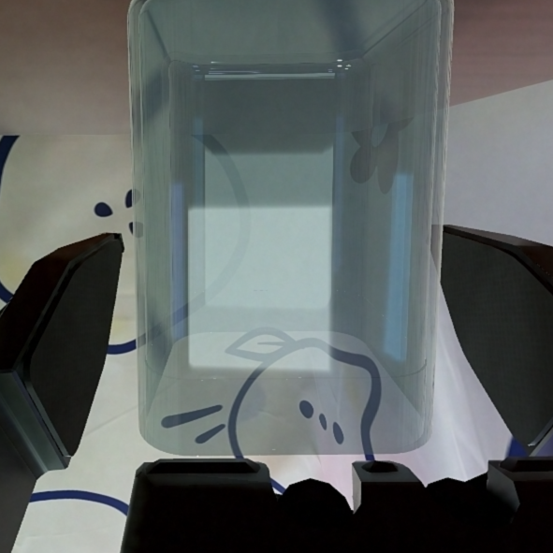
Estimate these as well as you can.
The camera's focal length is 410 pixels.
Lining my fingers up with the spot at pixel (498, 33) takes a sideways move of 6.4 centimetres to the right.
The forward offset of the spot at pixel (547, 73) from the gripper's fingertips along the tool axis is 9.0 centimetres.
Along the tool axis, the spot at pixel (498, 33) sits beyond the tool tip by 4.3 centimetres.
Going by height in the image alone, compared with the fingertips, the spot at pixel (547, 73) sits higher.
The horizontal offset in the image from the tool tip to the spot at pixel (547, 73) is 11.6 centimetres to the right.
